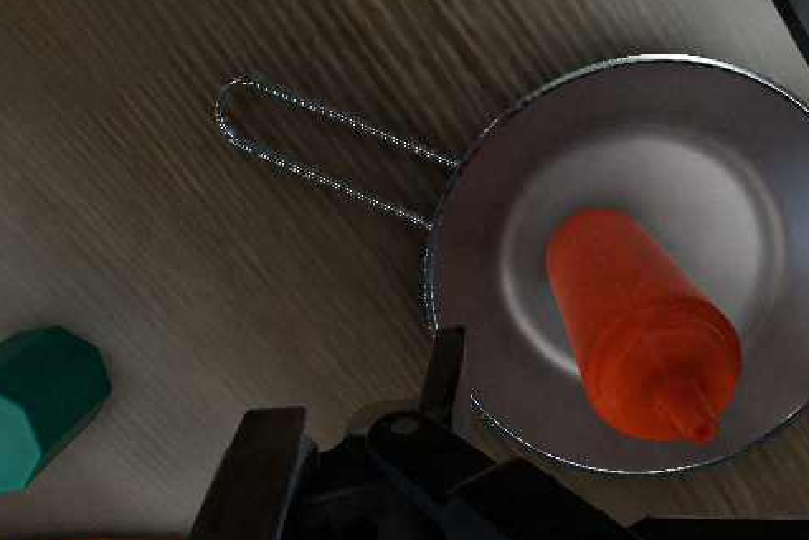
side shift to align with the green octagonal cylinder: Left 0.18 meters
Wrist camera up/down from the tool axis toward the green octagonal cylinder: Down
